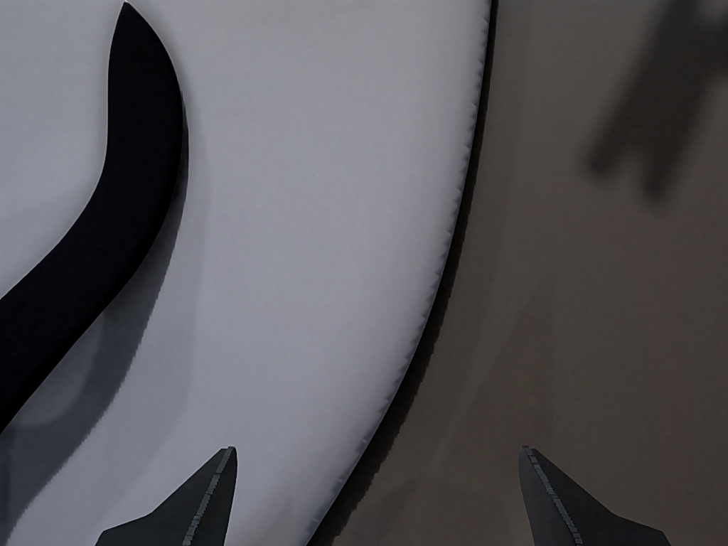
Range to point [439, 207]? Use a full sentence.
The estimated depth of point [439, 207] from the camera is 0.27 m.

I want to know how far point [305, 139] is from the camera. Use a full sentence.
From the viewpoint of this photo, point [305, 139] is 0.27 m away.

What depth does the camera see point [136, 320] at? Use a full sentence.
The camera is separated from point [136, 320] by 0.27 m.

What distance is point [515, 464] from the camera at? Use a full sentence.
Point [515, 464] has a depth from the camera of 0.28 m.

